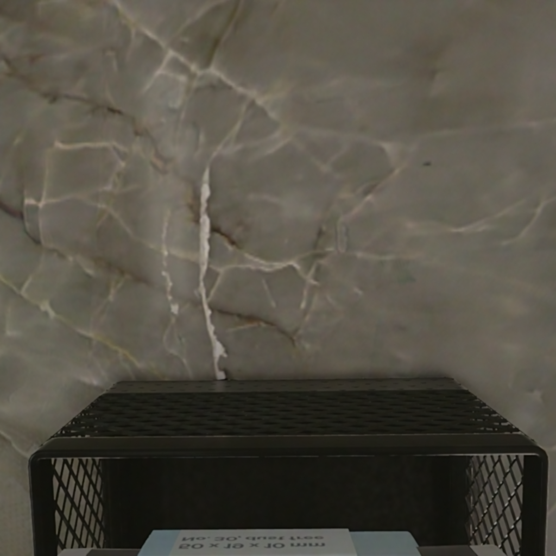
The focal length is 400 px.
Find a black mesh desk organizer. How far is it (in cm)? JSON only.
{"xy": [396, 443], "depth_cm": 7.8}
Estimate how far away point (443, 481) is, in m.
0.119
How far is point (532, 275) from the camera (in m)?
0.116
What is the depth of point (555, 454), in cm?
12.0
